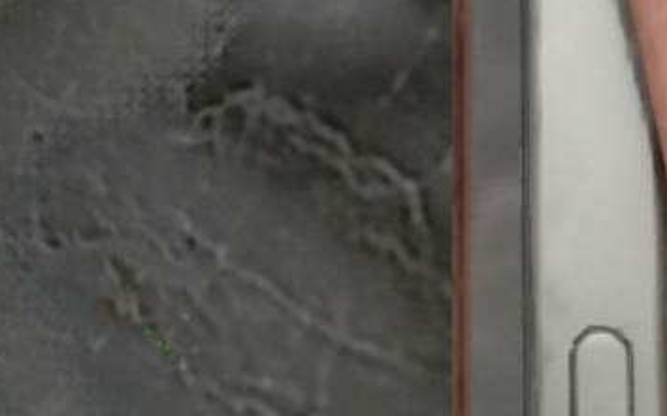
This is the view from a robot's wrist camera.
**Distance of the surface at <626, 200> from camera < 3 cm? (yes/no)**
no

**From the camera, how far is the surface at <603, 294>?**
about 7.1 cm

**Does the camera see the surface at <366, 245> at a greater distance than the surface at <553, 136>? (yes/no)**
yes

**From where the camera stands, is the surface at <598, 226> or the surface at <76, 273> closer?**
the surface at <598, 226>

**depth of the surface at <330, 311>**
about 17.4 cm

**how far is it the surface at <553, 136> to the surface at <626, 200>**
about 0.5 cm

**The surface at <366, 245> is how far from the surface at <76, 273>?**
about 4.3 cm

